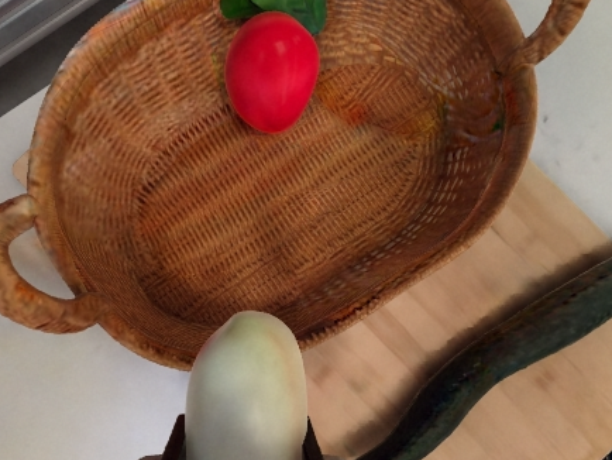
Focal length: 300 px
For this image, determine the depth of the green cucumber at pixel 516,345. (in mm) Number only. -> 269
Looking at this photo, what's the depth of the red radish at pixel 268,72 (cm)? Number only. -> 22.6
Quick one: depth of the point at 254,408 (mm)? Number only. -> 106
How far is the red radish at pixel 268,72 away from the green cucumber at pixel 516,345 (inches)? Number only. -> 11.2
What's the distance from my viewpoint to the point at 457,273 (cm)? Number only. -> 30.5
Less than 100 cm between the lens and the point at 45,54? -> yes
